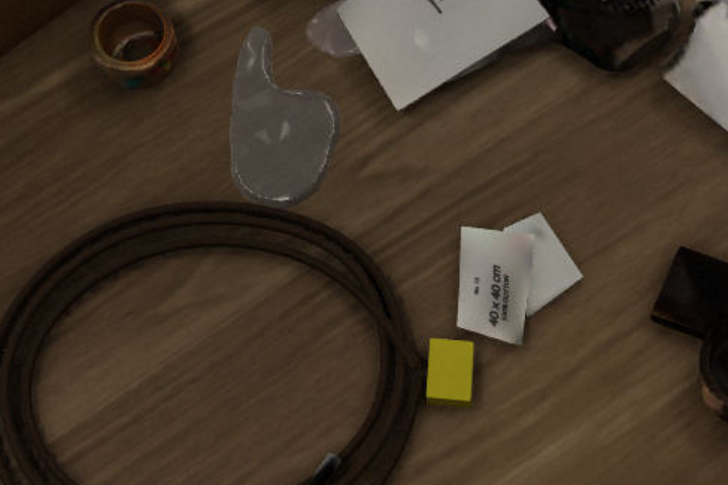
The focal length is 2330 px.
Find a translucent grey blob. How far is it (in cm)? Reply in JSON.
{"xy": [275, 139], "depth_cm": 124.7}
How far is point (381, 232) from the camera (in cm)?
123.3
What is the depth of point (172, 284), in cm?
122.6
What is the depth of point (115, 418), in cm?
119.5
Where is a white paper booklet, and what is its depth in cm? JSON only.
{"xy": [490, 8], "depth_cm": 126.6}
